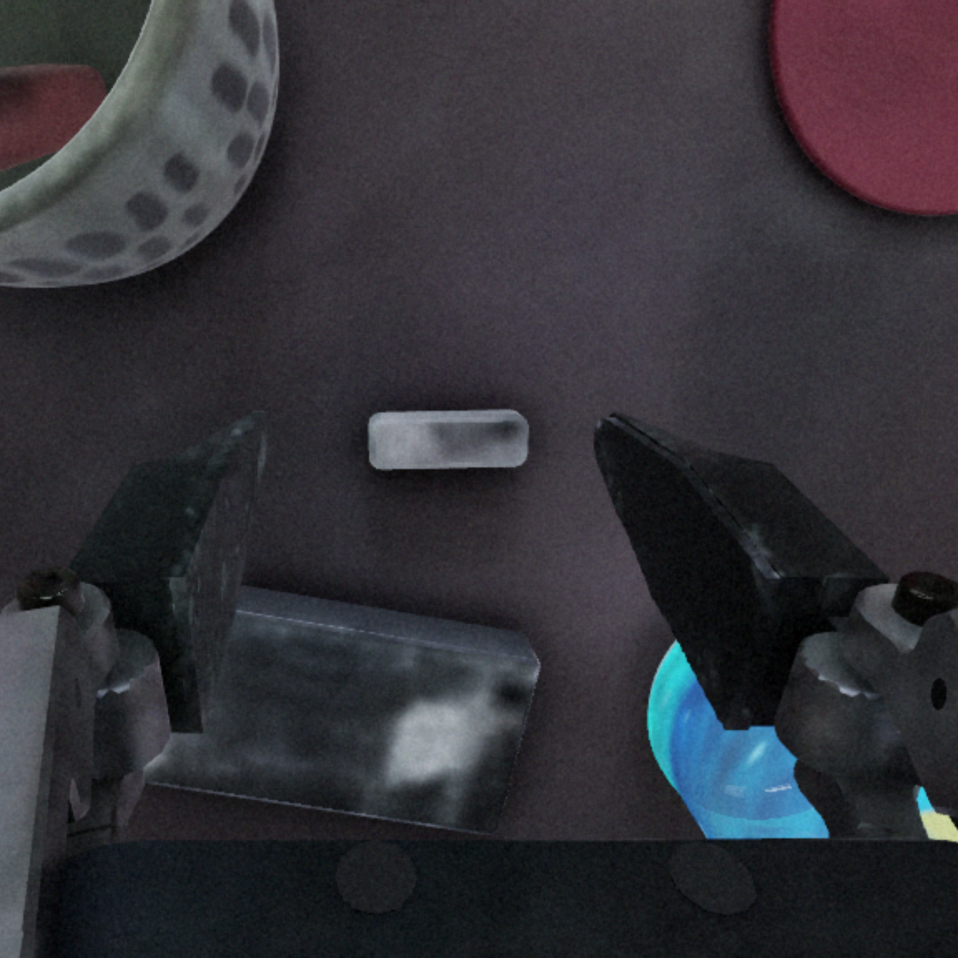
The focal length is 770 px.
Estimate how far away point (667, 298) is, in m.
0.20
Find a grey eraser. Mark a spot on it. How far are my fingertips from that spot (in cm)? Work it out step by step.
Where the fingertips would meet: pixel (431, 427), depth: about 13.5 cm
Grey eraser: pixel (408, 441), depth: about 19.1 cm
Forward = object depth - fingertip depth = 19.1 - 13.5 = 5.6 cm
Right of the fingertips: about -0.2 cm
Down from the fingertips: about 0.0 cm
Straight-line distance = sqrt(forward^2 + right^2 + down^2) = sqrt(5.6^2 + (-0.2)^2 + 0.0^2) = 5.6 cm
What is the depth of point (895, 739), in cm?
7.0
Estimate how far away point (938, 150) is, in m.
0.19
